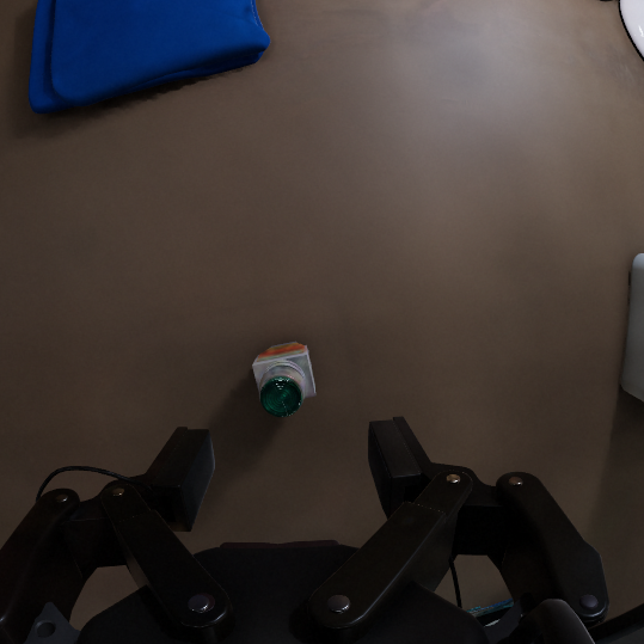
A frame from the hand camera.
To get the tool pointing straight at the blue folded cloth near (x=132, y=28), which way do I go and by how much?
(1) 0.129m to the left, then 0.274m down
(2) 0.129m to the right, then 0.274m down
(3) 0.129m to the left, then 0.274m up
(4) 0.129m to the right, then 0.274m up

3

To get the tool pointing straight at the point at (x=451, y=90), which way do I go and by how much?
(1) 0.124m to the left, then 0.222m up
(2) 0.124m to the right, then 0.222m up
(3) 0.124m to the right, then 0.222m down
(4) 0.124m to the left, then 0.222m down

2

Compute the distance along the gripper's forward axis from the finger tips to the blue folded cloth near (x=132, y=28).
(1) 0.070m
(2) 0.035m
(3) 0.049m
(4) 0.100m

4

